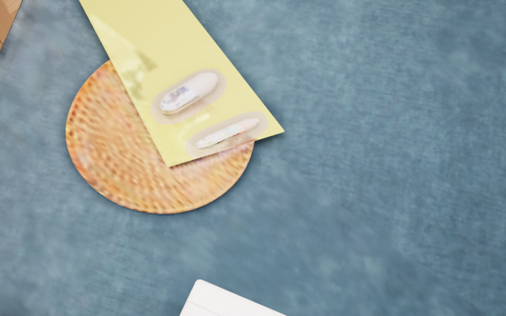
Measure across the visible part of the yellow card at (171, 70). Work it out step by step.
Actual size ~ 9.0 cm
Edge pixels: (128, 94), (218, 46)
Size in pixels = sqrt((218 - 128)**2 + (94 - 46)**2) = 102 px
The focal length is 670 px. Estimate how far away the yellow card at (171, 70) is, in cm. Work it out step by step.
Distance = focal length * actual size / size in pixels = 670 * 9.0 / 102 = 59.1 cm
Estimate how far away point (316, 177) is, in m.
0.57
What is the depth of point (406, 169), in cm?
57.6
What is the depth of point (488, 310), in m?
0.53
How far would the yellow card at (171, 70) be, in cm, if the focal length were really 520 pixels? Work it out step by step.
Distance = focal length * actual size / size in pixels = 520 * 9.0 / 102 = 45.9 cm
